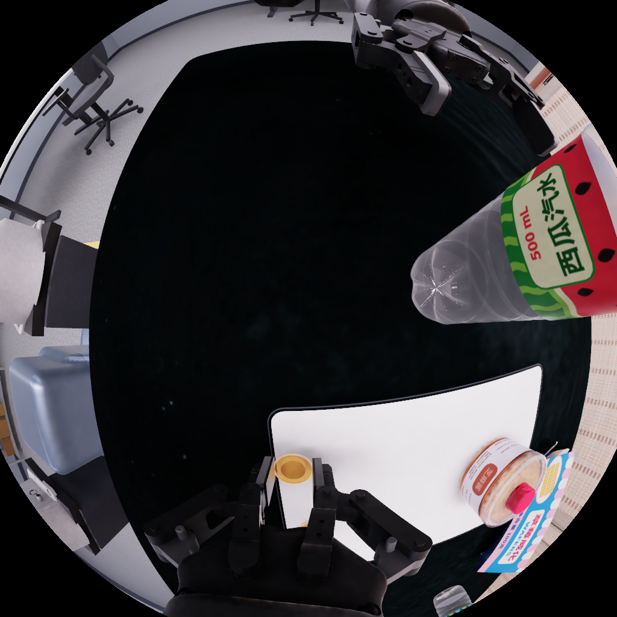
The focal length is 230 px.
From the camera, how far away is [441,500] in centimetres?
15.8

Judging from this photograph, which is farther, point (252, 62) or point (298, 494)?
point (252, 62)

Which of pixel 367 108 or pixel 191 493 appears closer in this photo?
pixel 191 493

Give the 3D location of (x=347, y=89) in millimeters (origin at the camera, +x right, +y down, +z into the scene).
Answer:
(49, -279, 201)

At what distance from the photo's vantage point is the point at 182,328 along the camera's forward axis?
18.1 centimetres

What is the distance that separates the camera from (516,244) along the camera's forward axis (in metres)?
0.057

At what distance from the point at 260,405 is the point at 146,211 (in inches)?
8.82

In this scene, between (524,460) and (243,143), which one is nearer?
(524,460)

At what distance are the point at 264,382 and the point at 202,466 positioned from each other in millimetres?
112

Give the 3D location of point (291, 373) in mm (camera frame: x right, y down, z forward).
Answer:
(-13, 51, 177)

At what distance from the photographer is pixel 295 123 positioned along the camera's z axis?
196mm

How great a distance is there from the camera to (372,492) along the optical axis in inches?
6.35

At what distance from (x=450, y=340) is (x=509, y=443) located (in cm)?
13.5

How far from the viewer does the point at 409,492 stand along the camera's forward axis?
16.0 centimetres

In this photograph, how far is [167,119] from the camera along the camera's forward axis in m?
0.203

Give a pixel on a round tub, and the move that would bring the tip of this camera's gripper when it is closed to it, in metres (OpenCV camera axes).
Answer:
(482, 472), offset (0.174, 0.033, -0.006)

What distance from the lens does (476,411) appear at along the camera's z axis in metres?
0.165

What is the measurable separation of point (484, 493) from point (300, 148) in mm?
369

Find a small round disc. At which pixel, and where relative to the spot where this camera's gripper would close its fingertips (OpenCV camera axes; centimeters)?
(299,473), offset (0.5, 0.3, 0.1)
